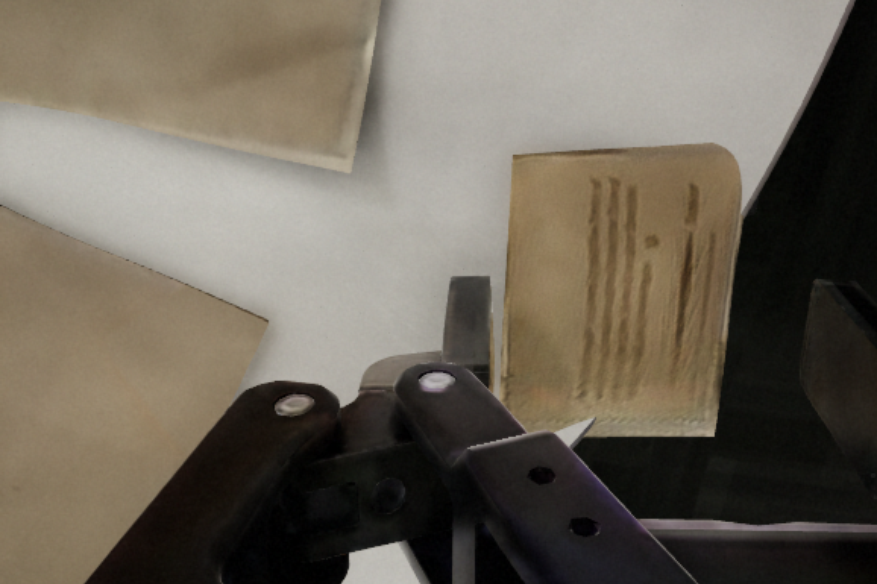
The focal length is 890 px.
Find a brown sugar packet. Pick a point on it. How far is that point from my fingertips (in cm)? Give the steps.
Where the fingertips would meet: at (642, 314), depth ≈ 17.1 cm
Brown sugar packet: at (577, 220), depth ≈ 17.5 cm
Forward = object depth - fingertip depth = 17.5 - 17.1 = 0.4 cm
Right of the fingertips ≈ -1.2 cm
Down from the fingertips ≈ -1.8 cm
Distance = √(forward² + right² + down²) = √(0.4² + (-1.2)² + (-1.8)²) = 2.2 cm
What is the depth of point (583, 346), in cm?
18.5
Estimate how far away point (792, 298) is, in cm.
98.1
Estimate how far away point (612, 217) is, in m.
0.174
